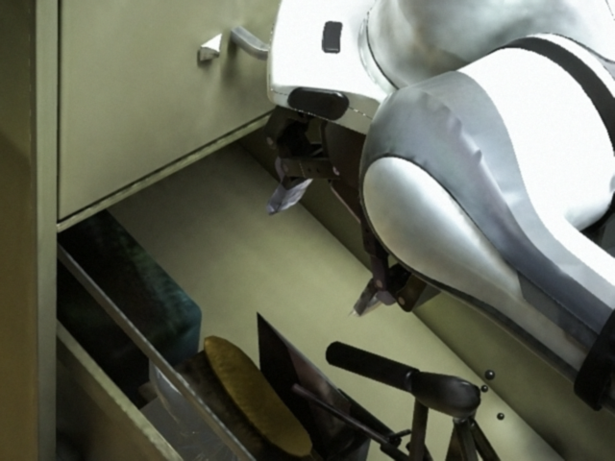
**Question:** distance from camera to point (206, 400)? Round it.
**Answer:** approximately 1.3 metres

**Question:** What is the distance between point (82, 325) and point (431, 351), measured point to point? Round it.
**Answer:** approximately 0.3 metres

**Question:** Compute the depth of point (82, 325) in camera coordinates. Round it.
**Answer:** approximately 1.4 metres

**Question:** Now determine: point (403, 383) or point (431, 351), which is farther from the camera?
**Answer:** point (431, 351)

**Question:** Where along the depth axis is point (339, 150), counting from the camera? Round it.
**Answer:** approximately 1.1 metres

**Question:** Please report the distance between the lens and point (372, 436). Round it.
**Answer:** approximately 1.3 metres

